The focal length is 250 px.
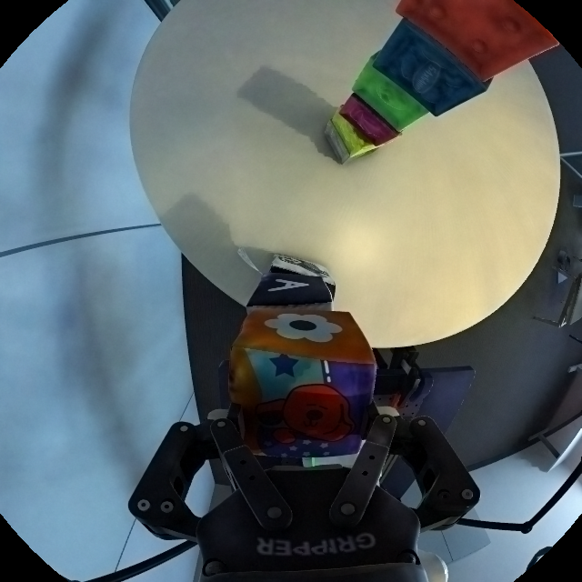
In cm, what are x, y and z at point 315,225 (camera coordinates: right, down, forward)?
(3.4, -9.4, 35.1)

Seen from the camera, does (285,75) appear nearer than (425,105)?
No

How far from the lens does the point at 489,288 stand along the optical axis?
1.250 ft

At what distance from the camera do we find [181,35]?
245mm

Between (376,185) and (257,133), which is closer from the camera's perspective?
(257,133)

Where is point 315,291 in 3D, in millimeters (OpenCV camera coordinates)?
(22, 0, 230)

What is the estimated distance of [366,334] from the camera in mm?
402

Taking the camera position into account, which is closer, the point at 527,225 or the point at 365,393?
the point at 365,393

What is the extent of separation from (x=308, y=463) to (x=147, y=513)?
1.769 ft

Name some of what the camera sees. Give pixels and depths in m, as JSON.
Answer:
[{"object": "grey cube", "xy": [334, 135], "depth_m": 0.284}, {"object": "blue cube", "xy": [454, 80], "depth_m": 0.081}, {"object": "colourful patterned cube", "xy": [286, 387], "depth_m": 0.124}]

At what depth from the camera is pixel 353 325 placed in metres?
0.162

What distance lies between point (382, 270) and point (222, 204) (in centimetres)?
26.0

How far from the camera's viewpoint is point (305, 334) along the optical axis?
14.3 cm

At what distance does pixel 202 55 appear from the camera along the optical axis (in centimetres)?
26.4

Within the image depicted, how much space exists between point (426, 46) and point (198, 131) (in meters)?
0.334

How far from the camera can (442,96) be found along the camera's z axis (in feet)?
0.328

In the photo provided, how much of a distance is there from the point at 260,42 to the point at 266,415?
48.6 cm

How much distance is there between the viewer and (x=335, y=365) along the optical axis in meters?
0.121
